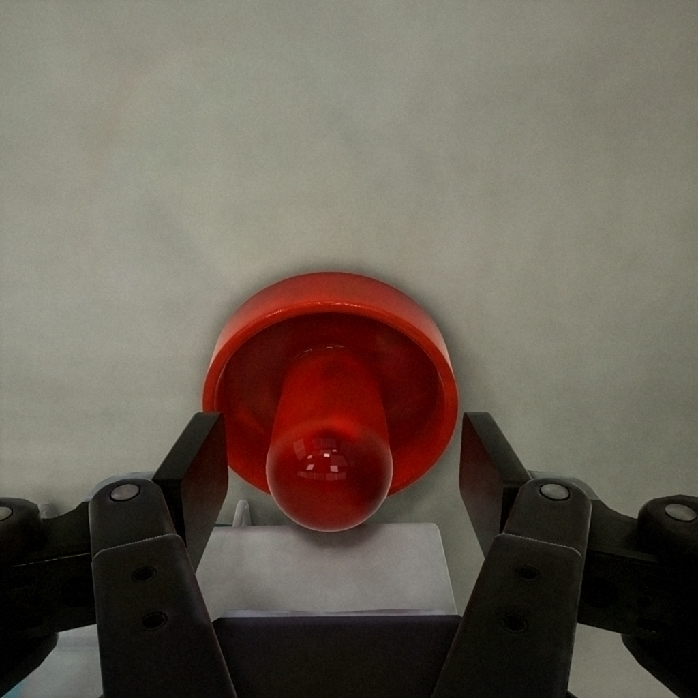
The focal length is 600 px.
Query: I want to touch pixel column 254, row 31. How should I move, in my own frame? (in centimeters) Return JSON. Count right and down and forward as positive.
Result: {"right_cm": -2.1, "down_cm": -9.7, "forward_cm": 1.7}
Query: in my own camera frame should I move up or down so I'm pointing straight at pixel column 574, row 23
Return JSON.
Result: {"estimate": "up"}
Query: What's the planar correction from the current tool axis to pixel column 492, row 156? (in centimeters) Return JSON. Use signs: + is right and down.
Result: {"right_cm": 3.9, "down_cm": -6.9}
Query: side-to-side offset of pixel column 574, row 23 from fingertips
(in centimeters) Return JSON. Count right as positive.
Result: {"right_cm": 5.5}
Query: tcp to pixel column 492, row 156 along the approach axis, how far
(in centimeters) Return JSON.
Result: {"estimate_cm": 2.5}
